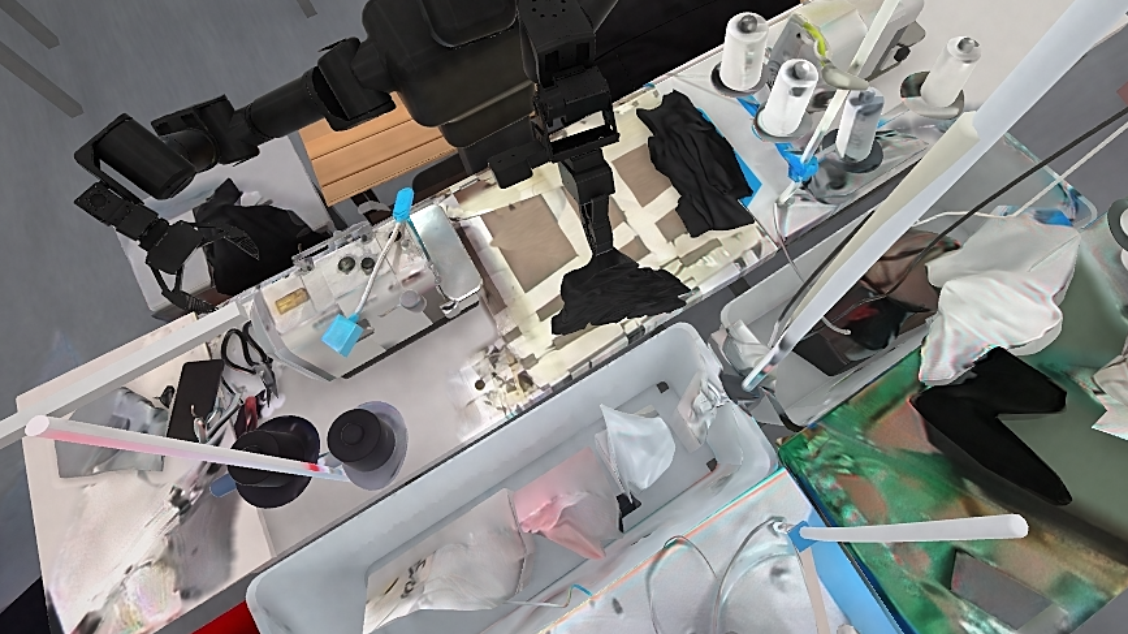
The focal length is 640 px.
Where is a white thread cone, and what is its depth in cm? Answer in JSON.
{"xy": [738, 74], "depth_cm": 129.5}
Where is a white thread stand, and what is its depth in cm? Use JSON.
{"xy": [841, 81], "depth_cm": 100.8}
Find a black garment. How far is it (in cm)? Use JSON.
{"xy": [590, 297], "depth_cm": 102.0}
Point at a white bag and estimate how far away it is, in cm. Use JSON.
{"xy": [470, 577], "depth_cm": 120.5}
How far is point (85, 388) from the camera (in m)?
0.515
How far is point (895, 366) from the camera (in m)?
1.294
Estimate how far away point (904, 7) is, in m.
1.402
